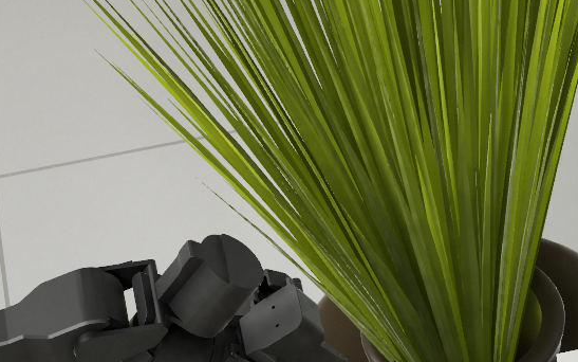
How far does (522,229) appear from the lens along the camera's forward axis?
12.033 ft

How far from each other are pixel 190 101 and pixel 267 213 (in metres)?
0.202

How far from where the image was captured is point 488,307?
146.68 inches

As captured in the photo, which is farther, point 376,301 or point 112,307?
point 376,301

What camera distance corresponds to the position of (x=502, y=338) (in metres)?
3.824

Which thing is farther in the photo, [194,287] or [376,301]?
[376,301]

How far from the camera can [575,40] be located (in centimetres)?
371.4

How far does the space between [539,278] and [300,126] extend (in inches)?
17.94

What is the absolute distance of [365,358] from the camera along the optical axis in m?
3.871

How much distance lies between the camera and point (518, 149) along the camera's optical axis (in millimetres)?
3638

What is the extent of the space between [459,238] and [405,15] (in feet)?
0.770

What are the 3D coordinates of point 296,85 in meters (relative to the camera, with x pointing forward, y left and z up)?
(3.425, -0.006, 0.081)

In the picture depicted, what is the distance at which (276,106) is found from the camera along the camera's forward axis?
3.577 m

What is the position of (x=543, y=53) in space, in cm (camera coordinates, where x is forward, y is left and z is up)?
(370.0, -23.3, 11.6)

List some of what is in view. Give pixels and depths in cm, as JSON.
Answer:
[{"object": "green grass plant", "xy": [451, 297], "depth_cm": 371.0}]

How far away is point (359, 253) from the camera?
12.226 ft

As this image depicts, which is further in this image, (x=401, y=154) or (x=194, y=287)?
(x=401, y=154)

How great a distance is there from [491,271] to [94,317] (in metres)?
0.671
